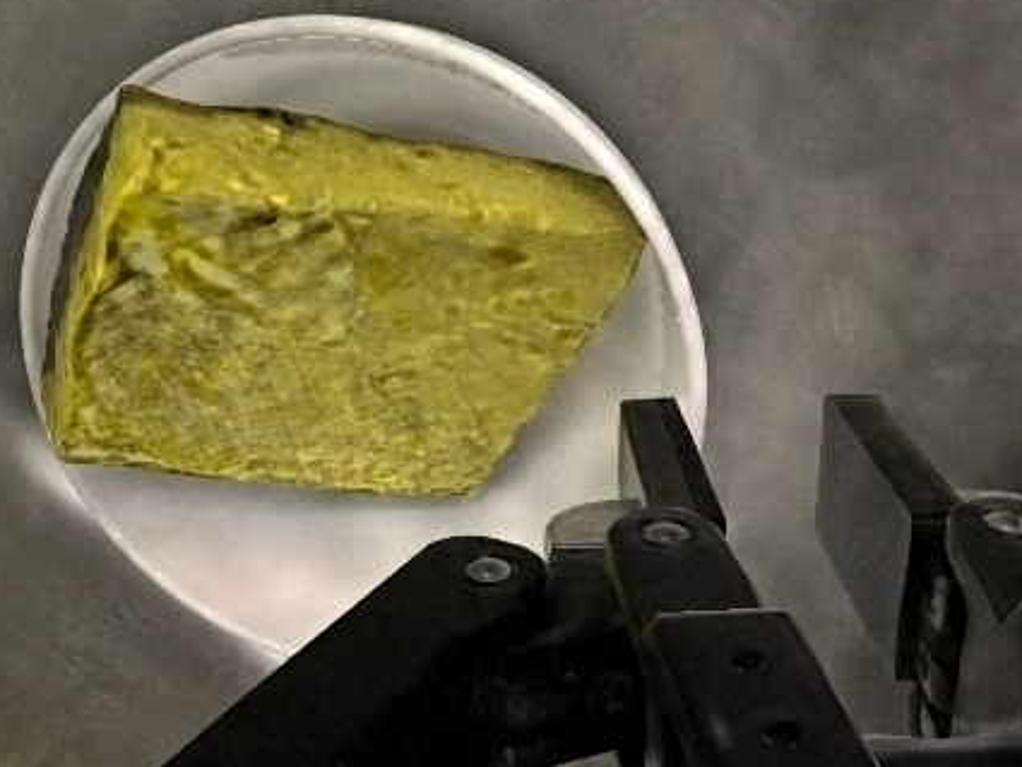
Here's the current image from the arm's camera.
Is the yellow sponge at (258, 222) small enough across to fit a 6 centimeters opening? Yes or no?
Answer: no
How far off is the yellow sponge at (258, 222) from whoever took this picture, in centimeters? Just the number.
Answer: 17.6
